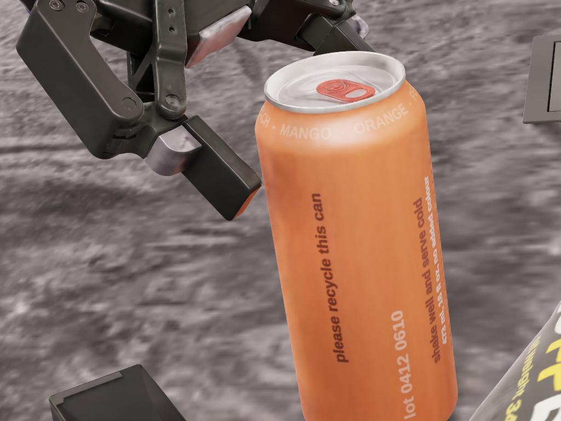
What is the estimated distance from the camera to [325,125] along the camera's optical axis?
56.9 cm

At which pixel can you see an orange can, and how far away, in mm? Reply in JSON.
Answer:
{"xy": [316, 115], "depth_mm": 569}

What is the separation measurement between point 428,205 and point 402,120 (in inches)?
1.57

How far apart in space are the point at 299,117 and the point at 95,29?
0.089m

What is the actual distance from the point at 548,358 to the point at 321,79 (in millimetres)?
189

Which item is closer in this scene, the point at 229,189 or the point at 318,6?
the point at 229,189

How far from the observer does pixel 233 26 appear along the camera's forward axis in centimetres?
61.5

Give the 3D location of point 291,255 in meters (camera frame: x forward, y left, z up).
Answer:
(0.600, -0.004, -0.018)

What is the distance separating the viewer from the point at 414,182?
586 mm

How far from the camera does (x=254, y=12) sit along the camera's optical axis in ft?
2.115

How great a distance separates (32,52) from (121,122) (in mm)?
50

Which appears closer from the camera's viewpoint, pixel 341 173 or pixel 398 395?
pixel 341 173

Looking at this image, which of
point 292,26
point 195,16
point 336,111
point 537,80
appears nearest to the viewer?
point 336,111

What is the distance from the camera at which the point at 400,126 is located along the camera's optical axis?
0.574 meters

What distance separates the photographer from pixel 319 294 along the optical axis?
60.0cm

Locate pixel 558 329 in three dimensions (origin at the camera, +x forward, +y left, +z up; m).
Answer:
(0.461, -0.083, -0.036)

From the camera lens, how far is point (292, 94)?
1.947ft

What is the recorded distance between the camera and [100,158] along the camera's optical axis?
0.574m
